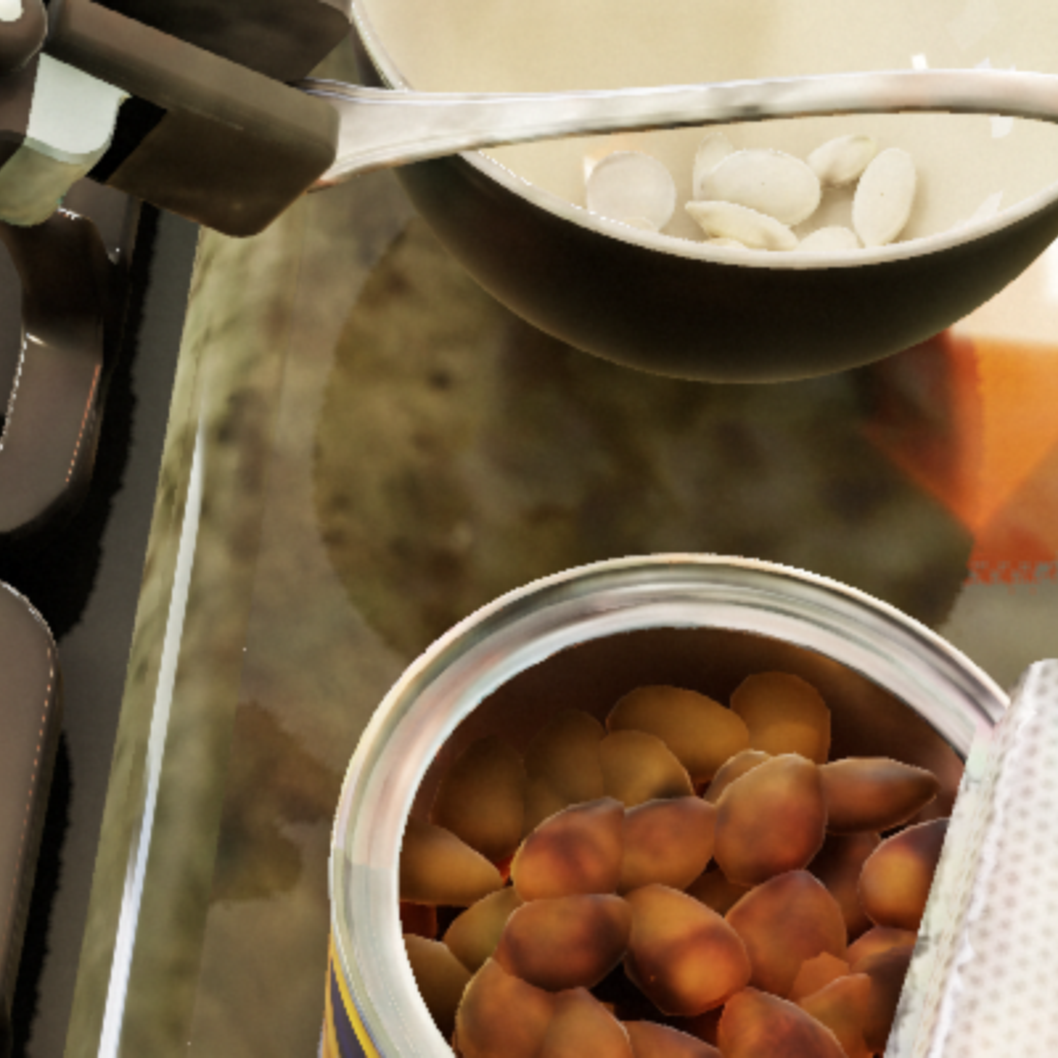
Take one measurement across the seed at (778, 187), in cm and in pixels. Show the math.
Actual size ≈ 1.6 cm
Endpoints: (717, 165), (819, 202)
Apparent size = sqrt((819 - 717)^2 + (202 - 165)^2) = 109 px
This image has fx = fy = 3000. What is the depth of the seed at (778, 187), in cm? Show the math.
Distance = focal length * actual size / apparent size = 3000 * 1.6 / 109 = 44.0 cm
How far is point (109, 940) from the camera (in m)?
0.40
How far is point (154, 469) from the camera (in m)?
0.63
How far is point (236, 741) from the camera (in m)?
0.41
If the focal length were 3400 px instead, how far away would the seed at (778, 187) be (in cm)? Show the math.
Distance = focal length * actual size / apparent size = 3400 * 1.6 / 109 = 49.9 cm
